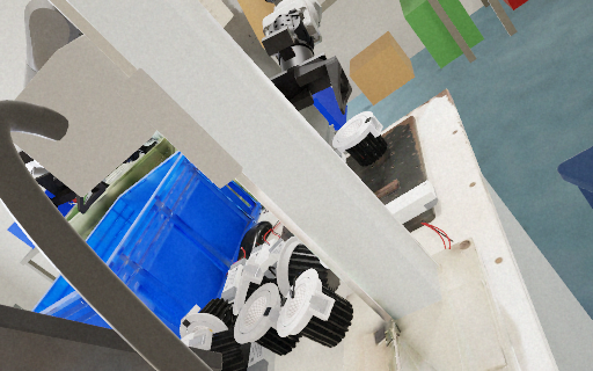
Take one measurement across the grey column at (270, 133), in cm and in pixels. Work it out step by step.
Physical size ≈ 7.4 cm
Edge pixels: (240, 164), (295, 108)
Size in the image = √((295 − 240)² + (164 − 108)²) = 78 px
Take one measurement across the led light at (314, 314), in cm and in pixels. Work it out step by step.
Physical size ≈ 8.8 cm
Edge pixels: (287, 295), (344, 335)
Size in the image = √((344 − 287)² + (335 − 295)²) = 70 px
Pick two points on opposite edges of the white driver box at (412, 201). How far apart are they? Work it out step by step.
Physical size ≈ 3.5 cm
Edge pixels: (407, 192), (420, 214)
Size in the image = √((420 − 407)² + (214 − 192)²) = 26 px
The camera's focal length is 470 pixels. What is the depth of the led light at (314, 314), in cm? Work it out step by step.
Depth = focal length × physical size / size in the image = 470 × 8.8 / 70 = 59.1 cm
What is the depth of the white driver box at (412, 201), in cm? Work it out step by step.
Depth = focal length × physical size / size in the image = 470 × 3.5 / 26 = 63.3 cm
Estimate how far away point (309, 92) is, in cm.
77.0
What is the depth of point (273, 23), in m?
0.822
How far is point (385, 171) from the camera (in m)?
0.783
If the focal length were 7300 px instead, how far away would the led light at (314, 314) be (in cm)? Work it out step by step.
Depth = focal length × physical size / size in the image = 7300 × 8.8 / 70 = 917.7 cm
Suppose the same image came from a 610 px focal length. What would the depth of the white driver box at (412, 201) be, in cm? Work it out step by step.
Depth = focal length × physical size / size in the image = 610 × 3.5 / 26 = 82.1 cm
